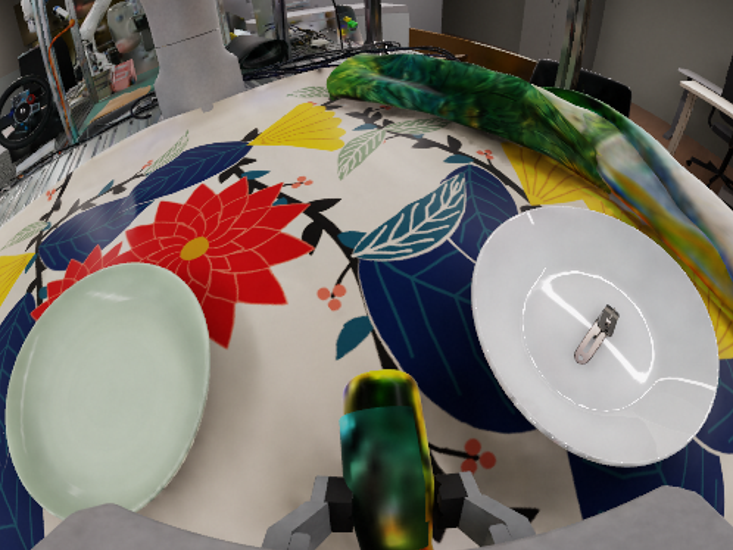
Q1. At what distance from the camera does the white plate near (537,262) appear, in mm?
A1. The white plate near (537,262) sits about 231 mm away.

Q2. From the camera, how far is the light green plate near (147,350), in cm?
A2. 20.1 cm from the camera.

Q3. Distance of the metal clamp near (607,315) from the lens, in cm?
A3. Estimated at 18.5 cm.

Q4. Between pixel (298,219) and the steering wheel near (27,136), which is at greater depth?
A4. I think the steering wheel near (27,136).

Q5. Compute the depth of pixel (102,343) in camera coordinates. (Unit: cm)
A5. Close to 20.2 cm.

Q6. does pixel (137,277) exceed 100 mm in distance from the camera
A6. Yes

